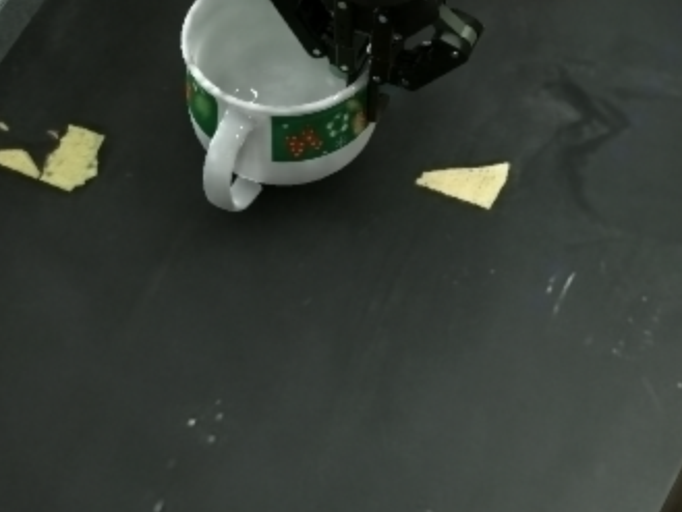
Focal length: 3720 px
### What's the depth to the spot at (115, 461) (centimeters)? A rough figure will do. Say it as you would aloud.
two hundred eleven centimetres

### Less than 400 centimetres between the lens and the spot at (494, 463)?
yes

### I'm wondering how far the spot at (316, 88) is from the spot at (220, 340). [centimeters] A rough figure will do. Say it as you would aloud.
nineteen centimetres

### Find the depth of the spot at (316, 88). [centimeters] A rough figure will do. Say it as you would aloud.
two hundred twenty-seven centimetres

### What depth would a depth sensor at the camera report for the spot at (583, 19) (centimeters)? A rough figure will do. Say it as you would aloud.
two hundred thirty-three centimetres

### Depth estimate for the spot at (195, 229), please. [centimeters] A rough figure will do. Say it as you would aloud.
two hundred twenty-two centimetres

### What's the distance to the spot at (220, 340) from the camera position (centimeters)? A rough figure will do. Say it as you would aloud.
two hundred sixteen centimetres

